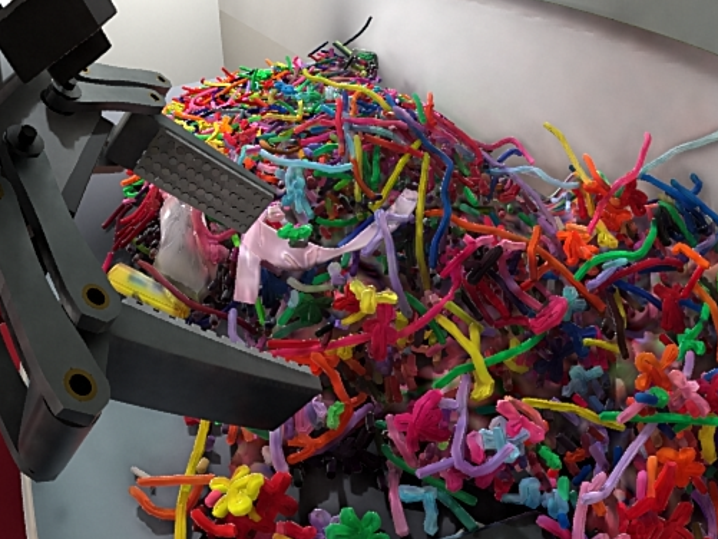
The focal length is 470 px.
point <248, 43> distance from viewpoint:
1608 mm
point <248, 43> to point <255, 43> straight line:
112 mm
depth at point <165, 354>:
91 mm
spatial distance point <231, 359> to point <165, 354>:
17 mm
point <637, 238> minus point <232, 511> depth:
149 mm
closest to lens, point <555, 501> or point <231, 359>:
Point <231, 359>
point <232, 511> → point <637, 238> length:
393 mm
